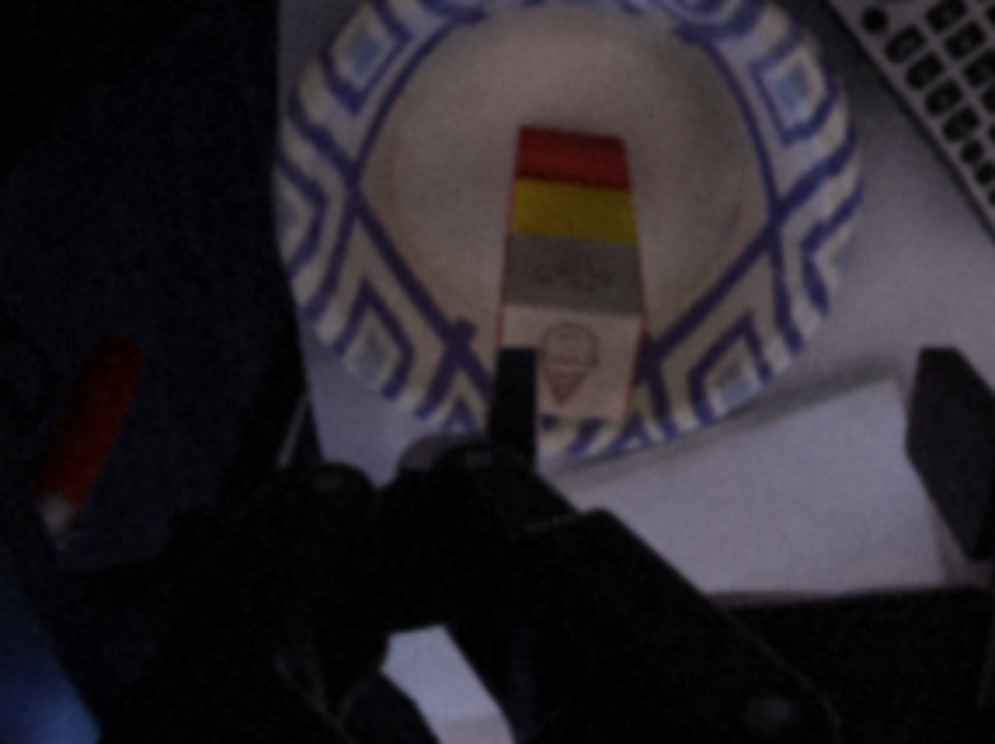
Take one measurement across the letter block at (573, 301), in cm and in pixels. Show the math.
Physical size ≈ 3.8 cm
Opposite edges: (562, 413), (580, 240)
Size in pixels = sqrt((580 - 562)^2 + (413 - 240)^2) = 174 px
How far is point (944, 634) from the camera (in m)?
0.091
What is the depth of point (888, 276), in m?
0.296
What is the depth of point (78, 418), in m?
0.297
